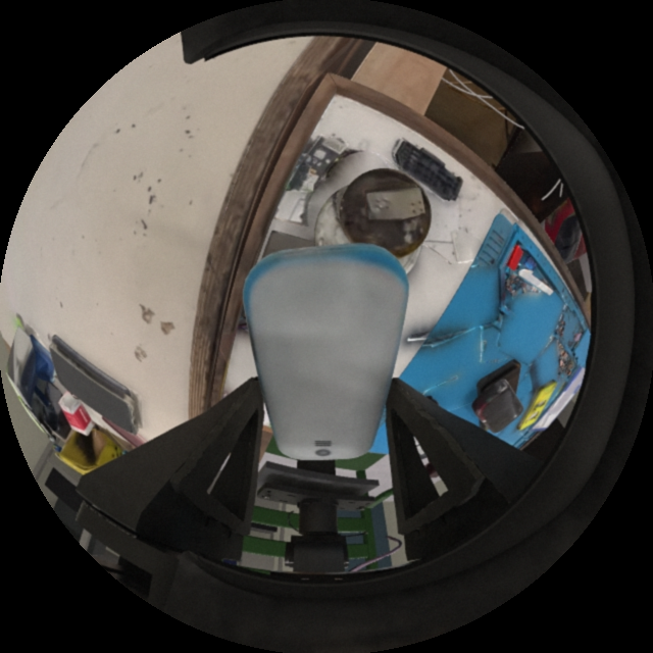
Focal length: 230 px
distance from camera to the point at (181, 515) ... 3.0 centimeters
range the white phone at (348, 318) to the small round tin at (402, 224) ... 8.7 centimeters
closer to camera (the small round tin at (402, 224) vs the black phone at (512, 372)) ... The small round tin
the white phone at (348, 318) z distance from camera ... 7.1 centimeters
the black phone at (512, 372) to the point at (387, 198) straight line ... 25.2 centimeters
the point at (457, 187) / the point at (181, 515) distance ... 21.8 centimeters
depth reading for the point at (266, 345) ... 7.6 centimeters
depth to the point at (233, 488) ... 6.5 centimeters
